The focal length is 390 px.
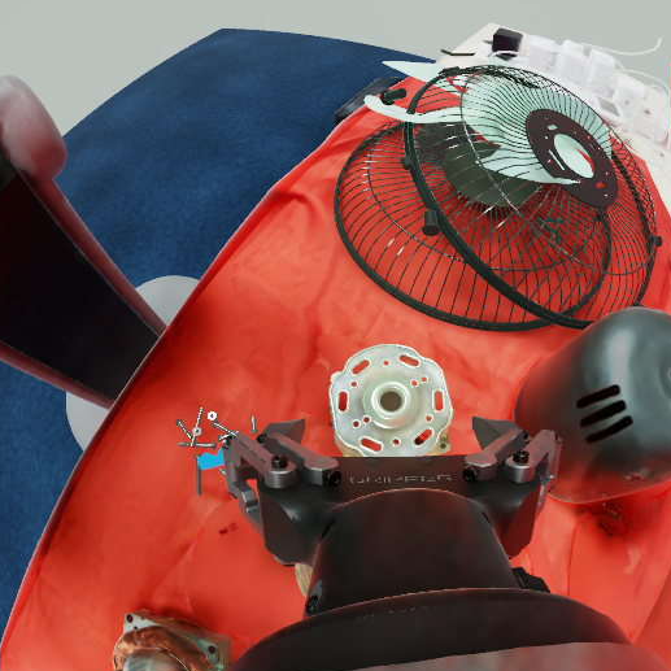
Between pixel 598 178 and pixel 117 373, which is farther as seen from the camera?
pixel 117 373

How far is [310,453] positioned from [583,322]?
22.4cm

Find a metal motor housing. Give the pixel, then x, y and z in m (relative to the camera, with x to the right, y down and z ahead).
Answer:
(374, 401), at (0.023, 0.039, 0.226)

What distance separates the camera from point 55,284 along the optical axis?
0.394m

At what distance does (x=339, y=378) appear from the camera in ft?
0.784

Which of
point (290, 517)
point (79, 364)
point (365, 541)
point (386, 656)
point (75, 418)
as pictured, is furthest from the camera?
point (75, 418)

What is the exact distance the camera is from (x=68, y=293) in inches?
16.67

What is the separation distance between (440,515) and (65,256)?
19.18 inches

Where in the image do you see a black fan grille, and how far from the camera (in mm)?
(435, 221), 219 mm

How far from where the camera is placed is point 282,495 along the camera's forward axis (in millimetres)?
110

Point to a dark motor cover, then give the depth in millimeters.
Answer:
(635,375), 137 millimeters

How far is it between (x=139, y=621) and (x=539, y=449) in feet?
0.815

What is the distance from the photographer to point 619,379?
0.461ft

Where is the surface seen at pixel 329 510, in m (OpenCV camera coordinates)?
(-0.002, 0.048, 0.098)

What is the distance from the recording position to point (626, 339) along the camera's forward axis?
14.7cm

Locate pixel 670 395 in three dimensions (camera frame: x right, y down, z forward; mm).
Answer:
(153, 29, 130)

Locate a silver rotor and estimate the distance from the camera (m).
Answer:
[152, 667], 0.141 m

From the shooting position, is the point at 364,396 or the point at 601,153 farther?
the point at 601,153

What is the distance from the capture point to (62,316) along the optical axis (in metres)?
0.433

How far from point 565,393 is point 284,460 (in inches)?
5.64

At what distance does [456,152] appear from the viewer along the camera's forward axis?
0.306m
